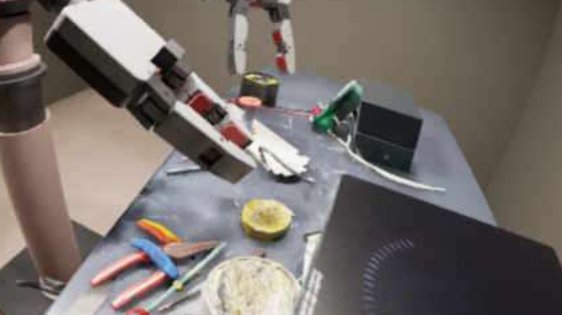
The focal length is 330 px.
Distance of the black box at (378, 133) relative to the yellow flux tin at (272, 224)?
a. 117 mm b. 354 mm c. 203 mm d. 67 mm
b. 354 mm
How wide does the yellow flux tin at (272, 224) measure?
a. 71 mm b. 15 mm c. 32 mm d. 7 mm
a. 71 mm
Say which is nearer to the lens: the yellow flux tin at (272, 224) or the solder wire spool.
a. the yellow flux tin b. the solder wire spool
a. the yellow flux tin
